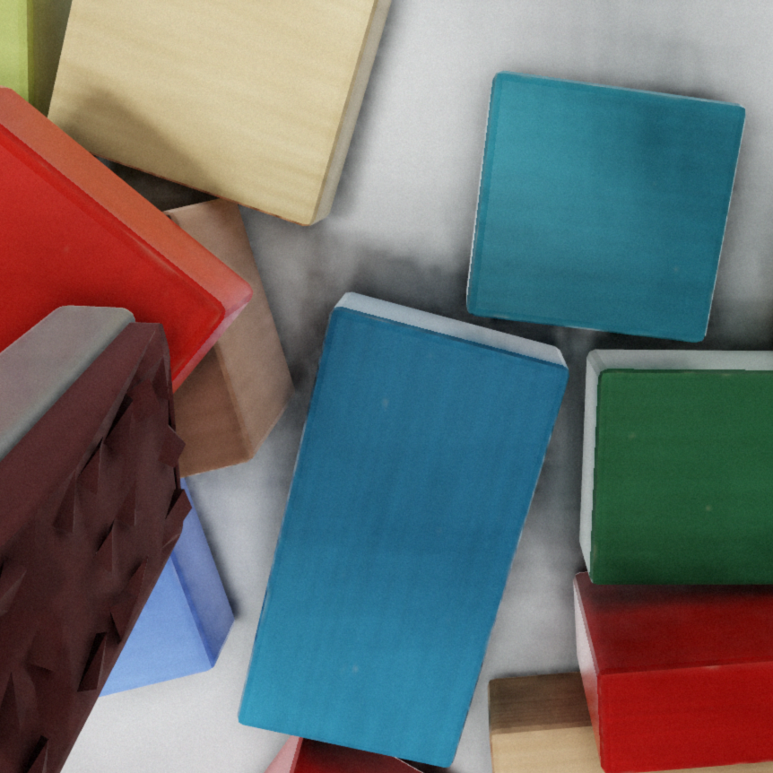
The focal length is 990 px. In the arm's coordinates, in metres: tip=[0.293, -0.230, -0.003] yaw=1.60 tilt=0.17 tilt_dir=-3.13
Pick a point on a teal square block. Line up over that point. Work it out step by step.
Teal square block: pixel (631, 215)
Where the gripper would land: (486, 309)
Gap right in the picture ~ 0.015 m
Gap up in the picture ~ 0.015 m
Picture right, in the arm's axes = (cos(yaw), sin(yaw)) = (cos(1.60), sin(1.60)) = (-0.029, 1.000)
Picture up, in the arm's axes = (-sin(yaw), cos(yaw)) = (-1.000, -0.029)
Move = gap right * picture right + gap up * picture up = 0.015 * (-0.029, 1.000) + 0.015 * (-1.000, -0.029) = (-0.015, 0.015) m
New position = tip + move = (0.293, -0.230) + (-0.015, 0.015) = (0.278, -0.215) m
Length of the move = sqrt((-0.015)**2 + 0.015**2) = 0.021 m
Already lined up (within 0.02 m)? 0.021 >= 0.02, so no
